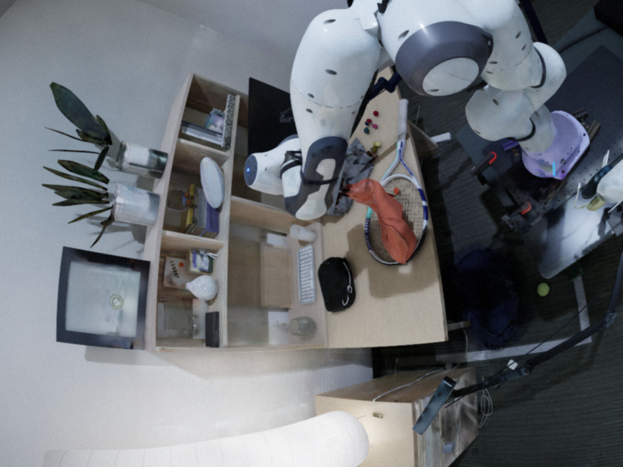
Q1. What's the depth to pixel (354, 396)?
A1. roughly 121.8 centimetres

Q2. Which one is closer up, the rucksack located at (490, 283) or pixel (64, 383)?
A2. pixel (64, 383)

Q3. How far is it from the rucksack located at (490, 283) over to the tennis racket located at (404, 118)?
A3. roughly 90.3 centimetres

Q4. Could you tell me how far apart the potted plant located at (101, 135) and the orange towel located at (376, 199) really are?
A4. roughly 102.9 centimetres

